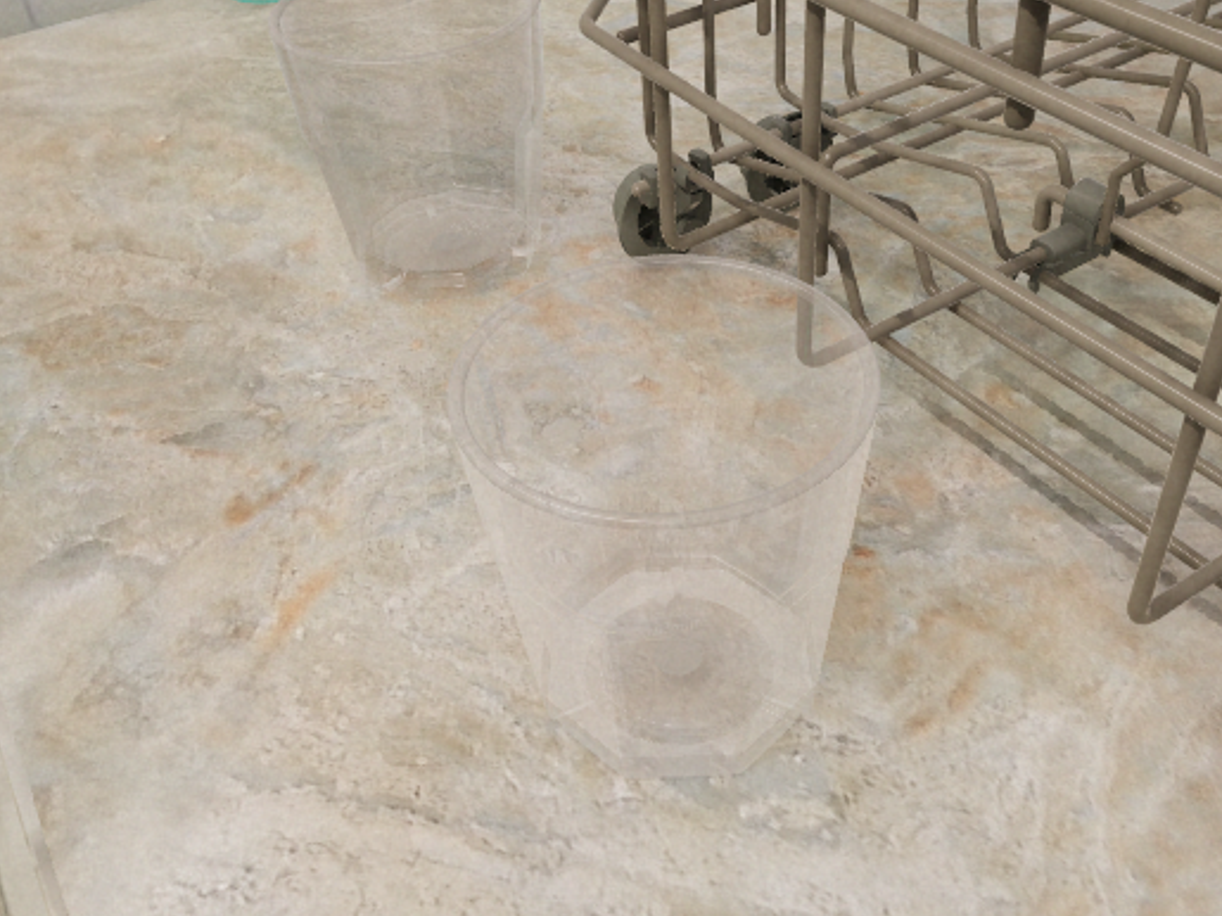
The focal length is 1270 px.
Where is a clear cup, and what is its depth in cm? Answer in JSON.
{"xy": [615, 544], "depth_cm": 21.9}
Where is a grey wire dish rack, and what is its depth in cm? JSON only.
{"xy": [679, 212], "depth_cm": 40.7}
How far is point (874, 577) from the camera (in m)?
0.323
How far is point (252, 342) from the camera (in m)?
0.414
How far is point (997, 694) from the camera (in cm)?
29.4
